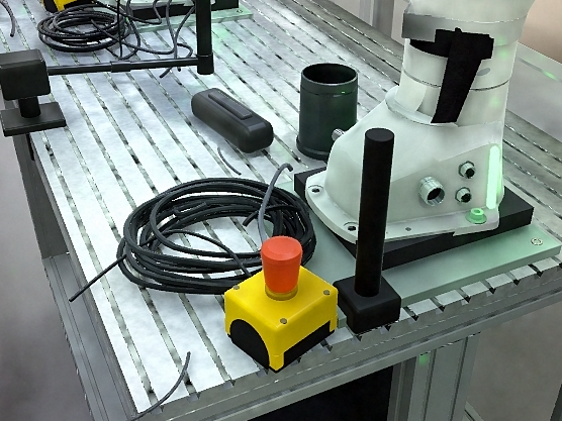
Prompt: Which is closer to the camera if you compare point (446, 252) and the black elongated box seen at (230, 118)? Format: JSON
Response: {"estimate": "point (446, 252)"}

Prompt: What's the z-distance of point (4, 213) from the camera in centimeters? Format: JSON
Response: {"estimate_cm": 212}

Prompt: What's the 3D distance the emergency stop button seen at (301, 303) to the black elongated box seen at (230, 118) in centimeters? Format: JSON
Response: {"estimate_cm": 39}

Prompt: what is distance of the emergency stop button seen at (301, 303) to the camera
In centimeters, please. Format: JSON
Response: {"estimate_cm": 60}

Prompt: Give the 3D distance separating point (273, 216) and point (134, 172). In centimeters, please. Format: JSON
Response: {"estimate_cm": 23}

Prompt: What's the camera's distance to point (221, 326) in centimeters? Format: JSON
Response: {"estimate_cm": 66}

